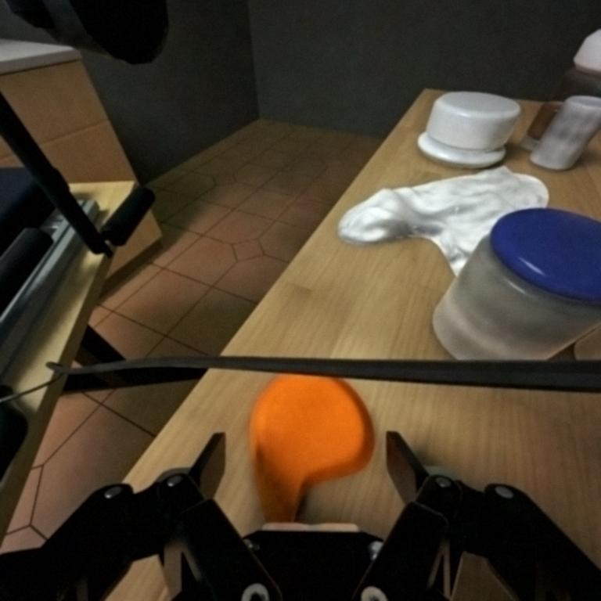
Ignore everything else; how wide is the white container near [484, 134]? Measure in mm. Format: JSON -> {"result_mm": 122}
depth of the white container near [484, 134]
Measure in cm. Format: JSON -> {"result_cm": 38.9}
